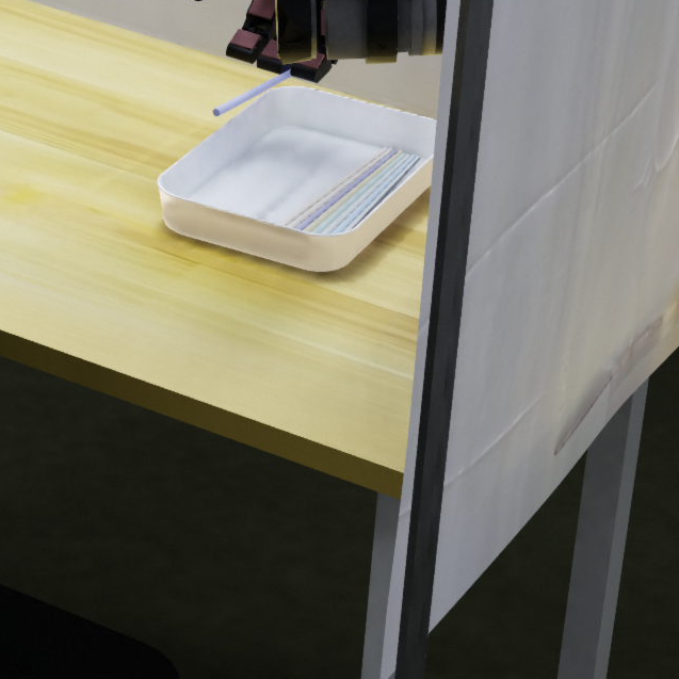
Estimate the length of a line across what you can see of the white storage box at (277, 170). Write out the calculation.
Physical size ≈ 20.8 cm
Edges: (192, 149), (410, 204)
Apparent size = √((410 − 192)² + (204 − 149)²) = 225 px
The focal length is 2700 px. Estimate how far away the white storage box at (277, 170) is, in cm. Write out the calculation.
Depth = focal length × physical size / apparent size = 2700 × 20.8 / 225 = 249.6 cm
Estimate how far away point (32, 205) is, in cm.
246.2
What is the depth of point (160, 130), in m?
2.619
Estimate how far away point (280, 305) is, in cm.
232.1
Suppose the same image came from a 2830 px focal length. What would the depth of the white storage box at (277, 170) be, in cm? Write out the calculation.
Depth = focal length × physical size / apparent size = 2830 × 20.8 / 225 = 261.6 cm
